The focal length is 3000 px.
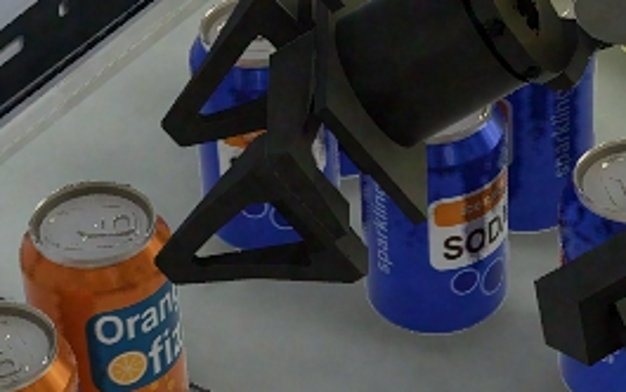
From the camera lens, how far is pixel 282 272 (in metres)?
1.141

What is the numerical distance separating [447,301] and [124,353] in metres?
0.162

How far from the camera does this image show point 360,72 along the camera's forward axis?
112.4 cm

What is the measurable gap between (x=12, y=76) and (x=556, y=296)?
64.5 centimetres

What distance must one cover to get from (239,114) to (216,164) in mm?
177

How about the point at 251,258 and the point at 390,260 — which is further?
the point at 390,260

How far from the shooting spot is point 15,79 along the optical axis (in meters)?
1.546

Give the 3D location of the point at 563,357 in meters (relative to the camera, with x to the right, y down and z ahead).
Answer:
(0.110, 0.071, 1.319)

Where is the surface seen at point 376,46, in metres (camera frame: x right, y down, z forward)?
(0.024, -0.056, 1.122)

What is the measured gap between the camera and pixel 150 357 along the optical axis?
4.193ft

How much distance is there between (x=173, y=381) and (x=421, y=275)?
124 mm

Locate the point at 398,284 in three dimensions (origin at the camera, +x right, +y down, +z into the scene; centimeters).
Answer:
(3.8, 4.0, 134.8)

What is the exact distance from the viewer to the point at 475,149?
1.306m

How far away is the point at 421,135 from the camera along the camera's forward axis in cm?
113.8

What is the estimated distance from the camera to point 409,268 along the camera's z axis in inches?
52.68

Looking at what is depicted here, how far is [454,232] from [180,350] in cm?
13.2

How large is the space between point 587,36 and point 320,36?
10.2 centimetres

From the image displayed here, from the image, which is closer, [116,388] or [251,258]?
[251,258]

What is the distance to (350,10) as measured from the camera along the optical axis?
1.164 meters

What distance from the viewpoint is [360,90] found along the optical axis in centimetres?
112.5
